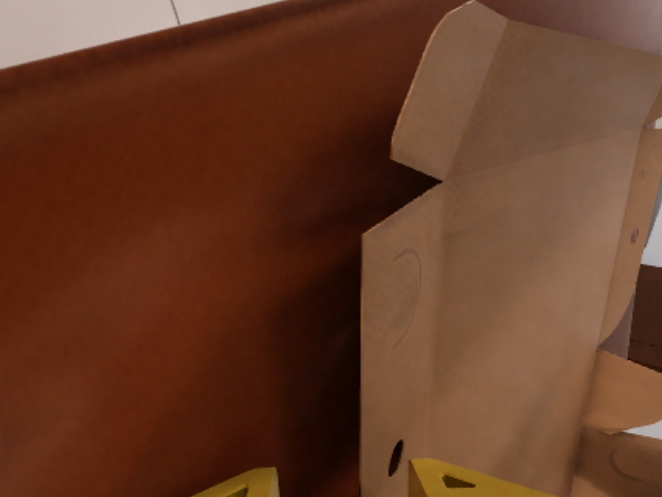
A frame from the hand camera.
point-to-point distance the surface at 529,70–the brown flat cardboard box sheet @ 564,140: 0.055 m
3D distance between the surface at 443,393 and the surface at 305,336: 0.058 m
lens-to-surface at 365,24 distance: 0.085 m
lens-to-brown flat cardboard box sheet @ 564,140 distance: 0.154 m
